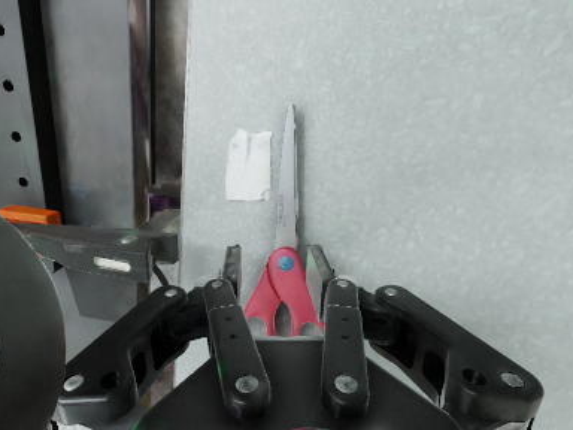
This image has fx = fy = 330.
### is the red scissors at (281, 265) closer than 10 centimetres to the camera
No

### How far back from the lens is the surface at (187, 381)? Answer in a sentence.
In this image, the depth of the surface at (187, 381) is roughly 9.3 centimetres.

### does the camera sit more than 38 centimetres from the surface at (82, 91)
No

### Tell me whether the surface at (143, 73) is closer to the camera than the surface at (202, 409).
No

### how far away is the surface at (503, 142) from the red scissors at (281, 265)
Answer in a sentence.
The distance of the red scissors at (281, 265) from the surface at (503, 142) is about 13.0 centimetres.

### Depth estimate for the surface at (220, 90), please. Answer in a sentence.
The camera is separated from the surface at (220, 90) by 17.5 centimetres.

